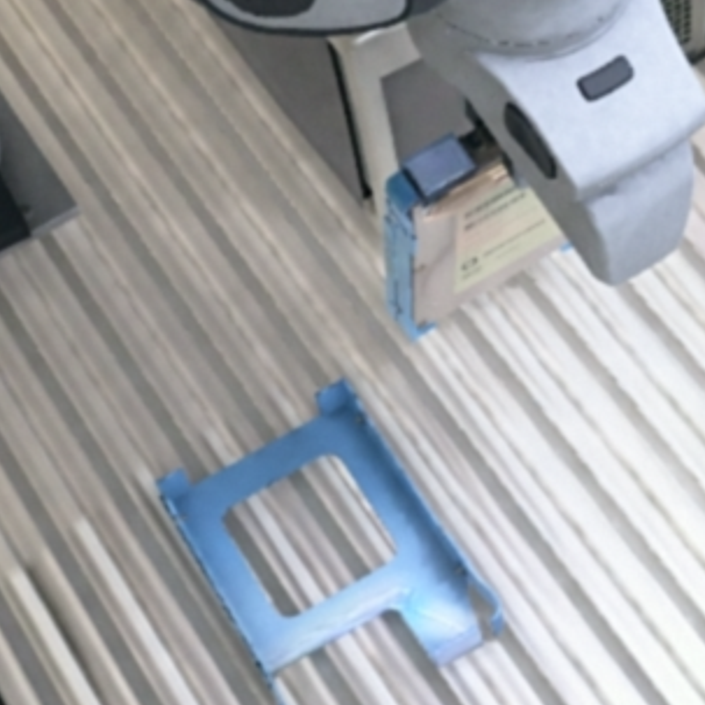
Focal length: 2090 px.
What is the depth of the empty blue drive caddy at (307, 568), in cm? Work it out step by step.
Actual size ≈ 11.2 cm
Endpoints: (228, 614), (425, 502)
Apparent size = √((425 − 228)² + (614 − 502)²) = 227 px
Distance from the camera = focal length × actual size / apparent size = 2090 × 11.2 / 227 = 103.1 cm
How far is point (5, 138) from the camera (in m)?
1.189
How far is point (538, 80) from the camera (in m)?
0.761
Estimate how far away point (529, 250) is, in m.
1.030
